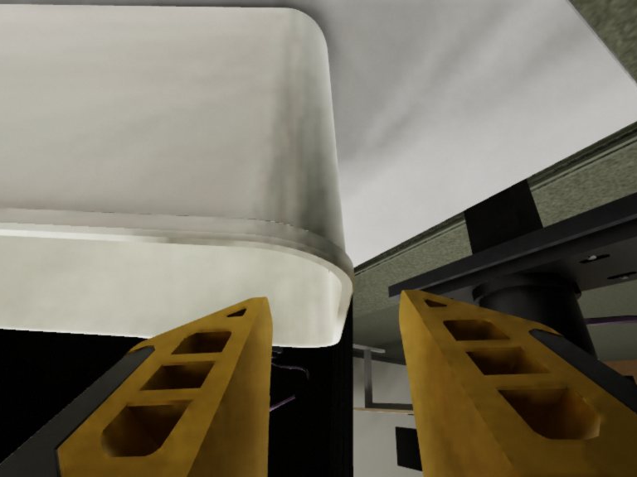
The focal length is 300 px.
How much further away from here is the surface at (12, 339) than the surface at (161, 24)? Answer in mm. My estimate is 1079 millimetres.
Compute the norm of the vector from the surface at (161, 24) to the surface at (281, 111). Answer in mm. Roughly 58 millimetres.
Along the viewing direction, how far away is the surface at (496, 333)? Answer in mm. Close to 67 millimetres.
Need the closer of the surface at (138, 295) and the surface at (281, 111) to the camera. The nearer one is the surface at (281, 111).
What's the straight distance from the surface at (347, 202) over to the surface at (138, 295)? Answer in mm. About 124 millimetres, straight-line.
